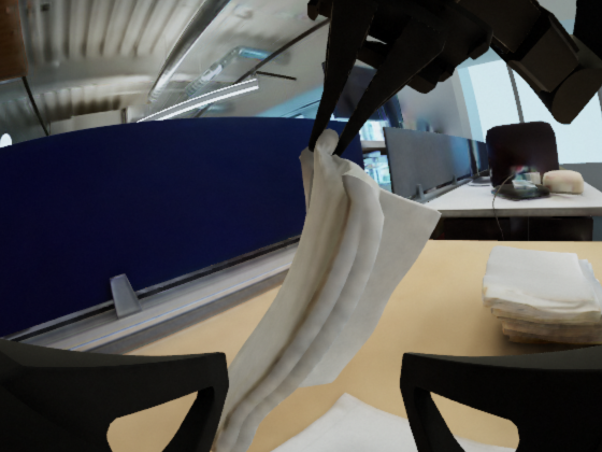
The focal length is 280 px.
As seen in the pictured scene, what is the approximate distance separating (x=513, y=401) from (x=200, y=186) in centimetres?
54.7

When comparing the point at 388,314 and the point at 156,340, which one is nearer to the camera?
the point at 388,314

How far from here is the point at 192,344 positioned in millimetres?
396

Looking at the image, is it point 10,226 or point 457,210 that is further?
point 457,210

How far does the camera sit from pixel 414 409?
0.217 ft

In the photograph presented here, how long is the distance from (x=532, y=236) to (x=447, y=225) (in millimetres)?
412

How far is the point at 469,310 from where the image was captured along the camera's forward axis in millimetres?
334

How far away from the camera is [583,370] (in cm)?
1.7

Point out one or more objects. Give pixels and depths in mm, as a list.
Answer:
- beige rounded block (568, 183): 670 mm
- black pouch (543, 191): 740 mm

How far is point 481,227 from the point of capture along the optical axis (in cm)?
104.6

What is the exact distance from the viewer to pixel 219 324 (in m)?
0.460

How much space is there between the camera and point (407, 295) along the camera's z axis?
0.434 m

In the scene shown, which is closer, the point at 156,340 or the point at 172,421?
the point at 172,421

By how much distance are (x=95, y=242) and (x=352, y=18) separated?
480mm

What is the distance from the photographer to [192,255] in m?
0.505

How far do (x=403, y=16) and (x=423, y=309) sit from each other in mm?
385

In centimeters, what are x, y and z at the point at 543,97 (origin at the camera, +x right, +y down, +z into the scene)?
(31.3, -17.0, 23.3)

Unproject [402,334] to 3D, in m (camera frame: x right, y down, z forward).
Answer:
(0.133, 0.143, 0.329)
